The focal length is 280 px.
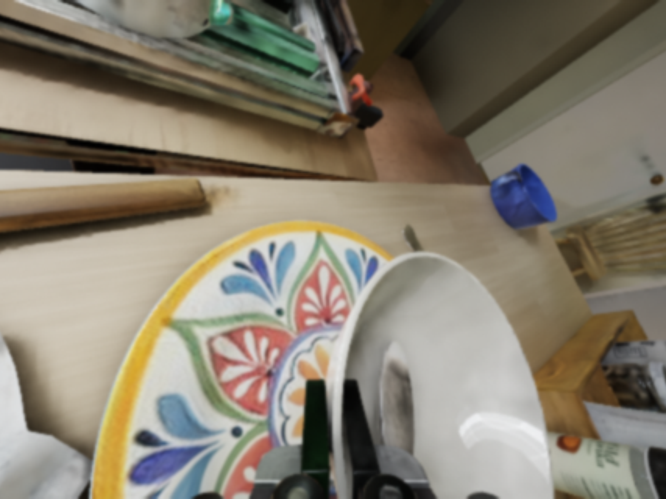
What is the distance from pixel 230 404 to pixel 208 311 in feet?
0.18

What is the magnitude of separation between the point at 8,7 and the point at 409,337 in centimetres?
35.4

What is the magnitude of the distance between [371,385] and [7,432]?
15.7cm

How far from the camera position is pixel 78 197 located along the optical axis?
139 millimetres

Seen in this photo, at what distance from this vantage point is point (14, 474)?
92 millimetres

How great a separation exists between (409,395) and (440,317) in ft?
0.16

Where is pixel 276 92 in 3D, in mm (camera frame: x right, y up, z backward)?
(-64, 175, -305)

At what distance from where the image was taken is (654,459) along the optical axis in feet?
0.76

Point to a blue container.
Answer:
(531,206)

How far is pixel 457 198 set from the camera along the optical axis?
0.42m

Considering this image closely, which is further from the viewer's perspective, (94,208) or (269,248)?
(269,248)

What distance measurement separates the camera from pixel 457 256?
1.200 ft

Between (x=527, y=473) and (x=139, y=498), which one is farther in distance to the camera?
(x=527, y=473)

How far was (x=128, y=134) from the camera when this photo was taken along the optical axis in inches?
9.37

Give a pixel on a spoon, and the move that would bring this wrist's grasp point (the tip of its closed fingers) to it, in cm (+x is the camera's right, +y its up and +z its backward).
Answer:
(396, 375), offset (3.8, -1.4, -5.8)

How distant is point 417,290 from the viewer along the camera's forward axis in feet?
0.53

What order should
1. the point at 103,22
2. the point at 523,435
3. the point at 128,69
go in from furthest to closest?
the point at 128,69, the point at 103,22, the point at 523,435

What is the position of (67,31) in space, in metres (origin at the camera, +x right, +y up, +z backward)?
(-0.206, 0.169, -0.199)

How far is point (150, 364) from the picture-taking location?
0.13 metres
